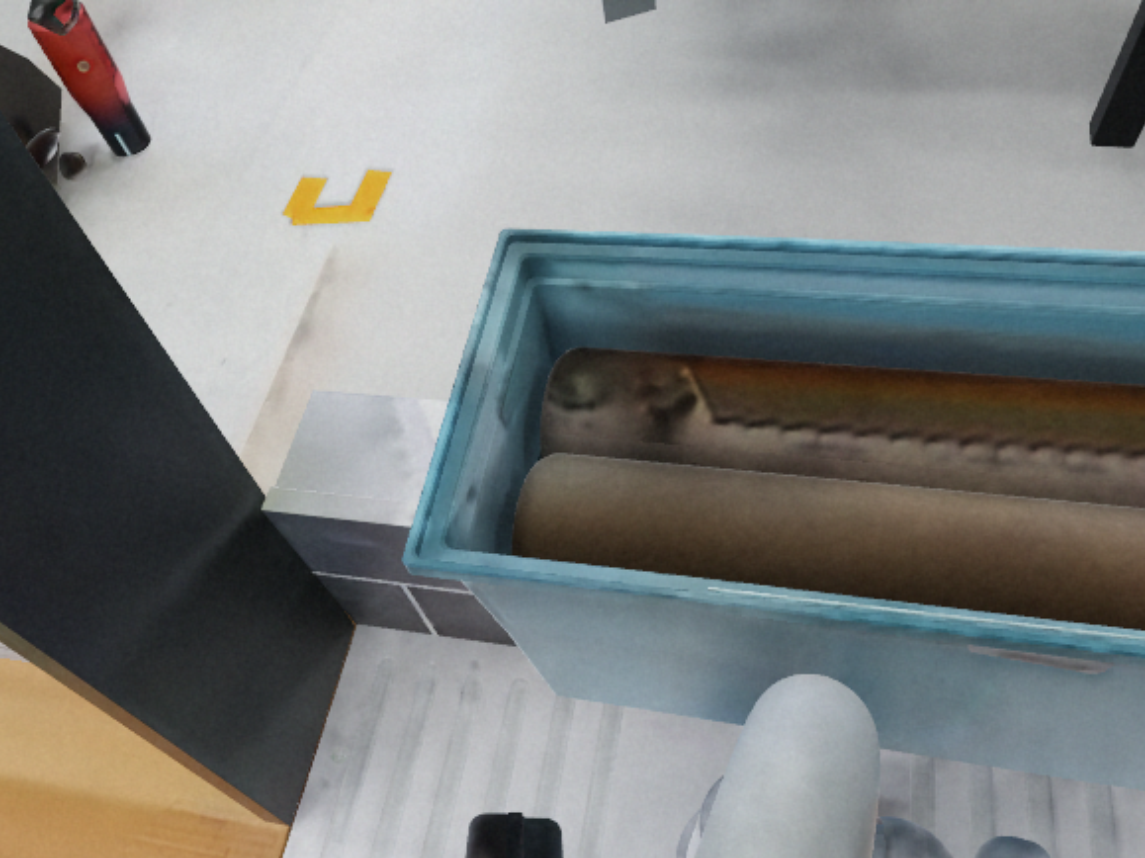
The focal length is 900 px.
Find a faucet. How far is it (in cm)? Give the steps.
Location: (754, 841)
Edges: (712, 805), (874, 837)
Size in the image = √((874 - 712)² + (837 - 805)²) = 165 px
Real size ≈ 2.0 cm
Depth = focal length × real size / size in the image = 900 × 2.0 / 165 = 10.9 cm
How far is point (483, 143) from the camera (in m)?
1.45
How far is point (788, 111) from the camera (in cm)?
138.4
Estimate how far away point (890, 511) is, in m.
0.20
